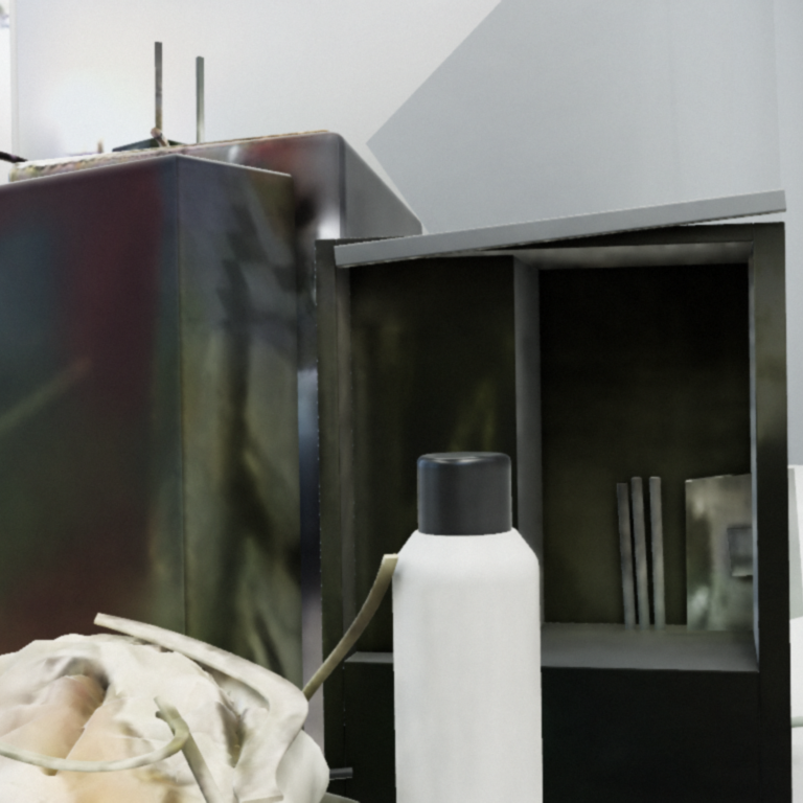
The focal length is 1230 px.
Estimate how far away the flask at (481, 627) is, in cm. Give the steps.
Actual size ≈ 7.5 cm
Opposite edges: (393, 629), (539, 626)
Apparent size = √((539 − 393)² + (629 − 626)²) = 146 px
Distance = focal length × actual size ÷ apparent size = 1230 × 7.5 ÷ 146 = 63.2 cm
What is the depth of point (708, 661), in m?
0.83
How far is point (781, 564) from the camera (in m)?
0.79
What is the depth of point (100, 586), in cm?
88.6
